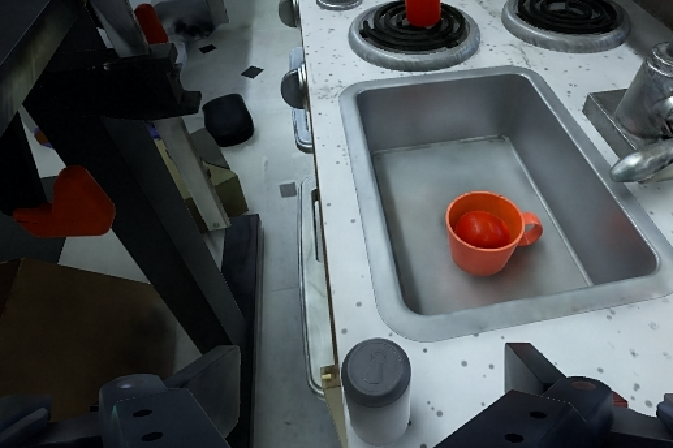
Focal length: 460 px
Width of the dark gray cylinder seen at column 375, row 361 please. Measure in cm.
2.6

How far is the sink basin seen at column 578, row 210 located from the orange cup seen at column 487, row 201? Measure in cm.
7.0

